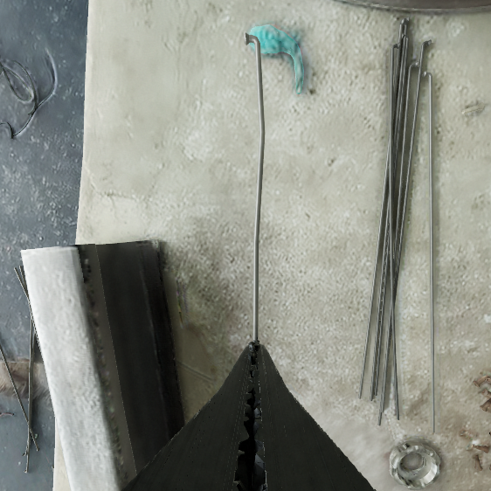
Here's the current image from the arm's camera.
Compute the distance along the gripper's forward axis from the finger tips to the silver ring at pixel x=425, y=477. In centimetres, please. Digits only. -> 4.3
I need to point straight at the silver ring at pixel x=425, y=477. How much left/right, how much up/down (centimetres)? -> right 13.6 and down 16.3
How far should the end effector advance along its axis to be level with the straight spoke at pixel x=391, y=264 (centimetres)? Digits only. -> 8.3
